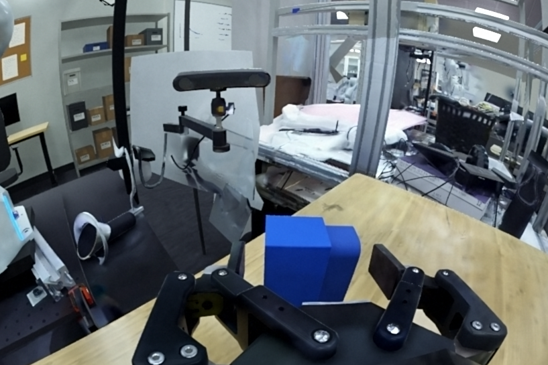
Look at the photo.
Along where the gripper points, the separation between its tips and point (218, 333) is 0.5 inches.
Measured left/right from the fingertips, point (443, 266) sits 8.9 inches right.
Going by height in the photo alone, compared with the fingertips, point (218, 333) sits lower.
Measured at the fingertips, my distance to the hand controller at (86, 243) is 15.1 inches.
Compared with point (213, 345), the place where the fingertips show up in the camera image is higher.
